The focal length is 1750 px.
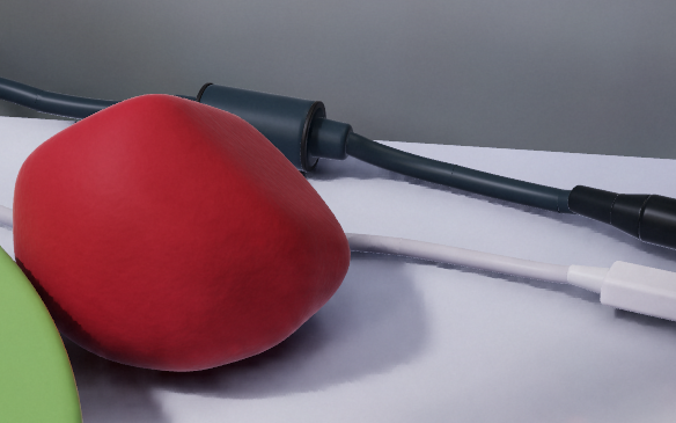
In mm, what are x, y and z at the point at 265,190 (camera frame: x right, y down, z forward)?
(-12, -3, 293)

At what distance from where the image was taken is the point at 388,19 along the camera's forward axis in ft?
1.448

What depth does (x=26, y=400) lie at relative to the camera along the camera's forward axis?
0.258m

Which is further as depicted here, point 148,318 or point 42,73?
point 42,73

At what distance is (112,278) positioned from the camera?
0.284 m

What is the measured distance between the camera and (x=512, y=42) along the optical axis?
17.41 inches

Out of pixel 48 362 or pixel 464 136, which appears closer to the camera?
pixel 48 362

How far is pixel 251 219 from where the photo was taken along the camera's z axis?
28.6 cm

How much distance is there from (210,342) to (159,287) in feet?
0.045

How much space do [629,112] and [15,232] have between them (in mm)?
200

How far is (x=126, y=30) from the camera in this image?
0.447 m

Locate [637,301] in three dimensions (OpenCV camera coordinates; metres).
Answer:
(0.056, 0.017, 0.326)

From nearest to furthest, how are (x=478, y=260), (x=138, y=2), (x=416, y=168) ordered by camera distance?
(x=478, y=260)
(x=416, y=168)
(x=138, y=2)

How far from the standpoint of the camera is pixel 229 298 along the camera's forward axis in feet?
0.939

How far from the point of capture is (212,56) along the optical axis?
1.472 ft

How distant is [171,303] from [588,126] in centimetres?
19.4

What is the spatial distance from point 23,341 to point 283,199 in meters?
0.051
